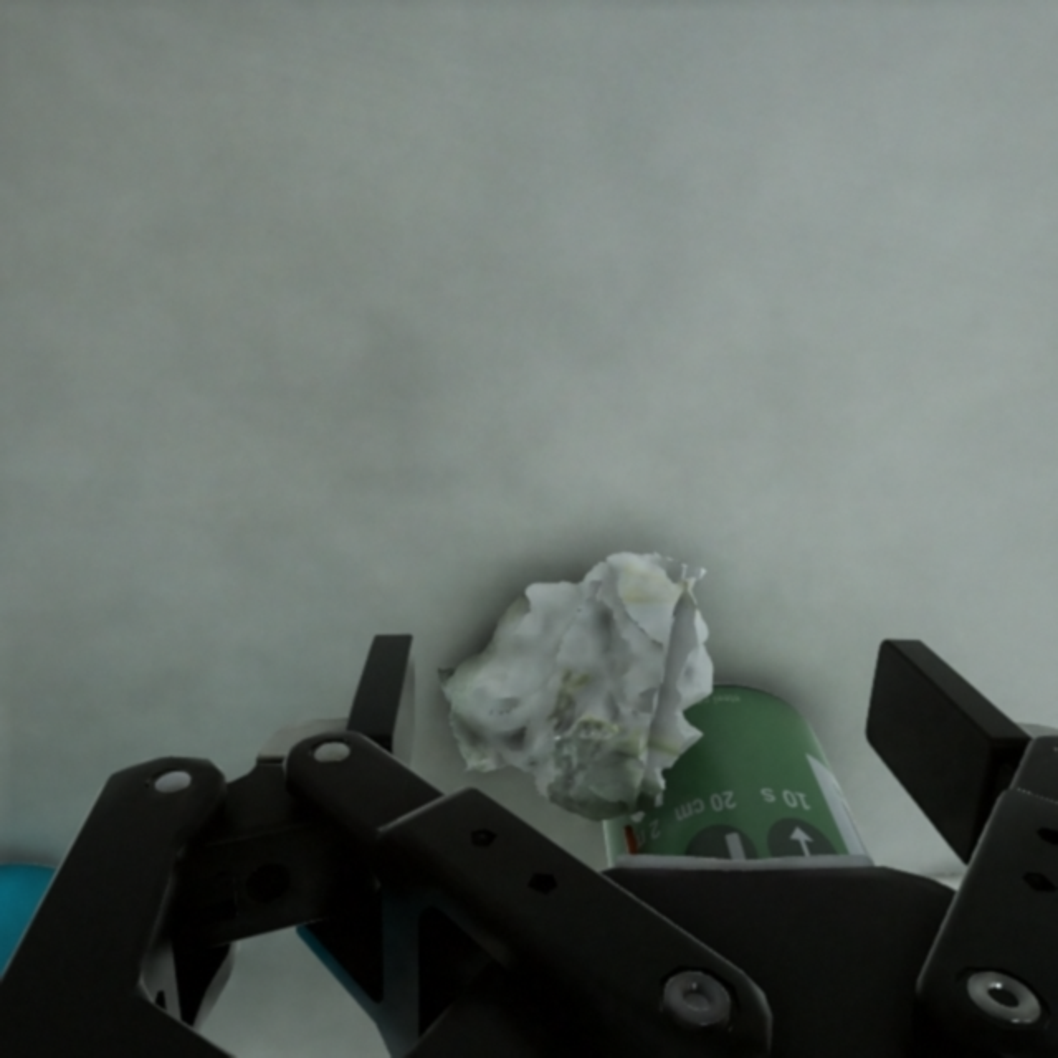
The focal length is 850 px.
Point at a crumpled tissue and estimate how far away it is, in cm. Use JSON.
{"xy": [612, 700], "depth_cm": 19.4}
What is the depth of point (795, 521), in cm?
21.5
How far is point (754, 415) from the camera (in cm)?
20.0
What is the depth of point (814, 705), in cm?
24.5
